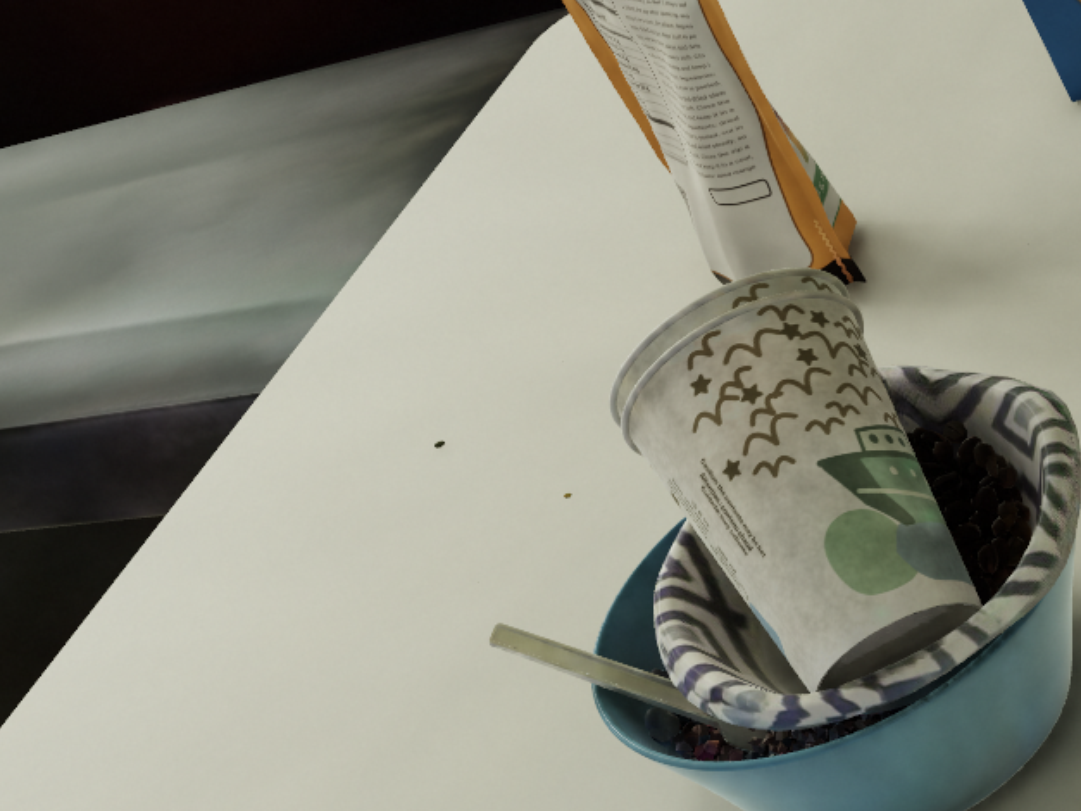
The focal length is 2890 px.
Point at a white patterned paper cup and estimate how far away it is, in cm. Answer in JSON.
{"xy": [821, 463], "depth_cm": 90.2}
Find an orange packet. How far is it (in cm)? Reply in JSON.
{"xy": [657, 25], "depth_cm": 121.9}
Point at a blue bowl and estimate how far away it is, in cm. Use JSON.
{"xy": [799, 796], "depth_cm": 92.1}
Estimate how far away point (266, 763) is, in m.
1.187
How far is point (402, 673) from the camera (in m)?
1.189
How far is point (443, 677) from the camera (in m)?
1.170
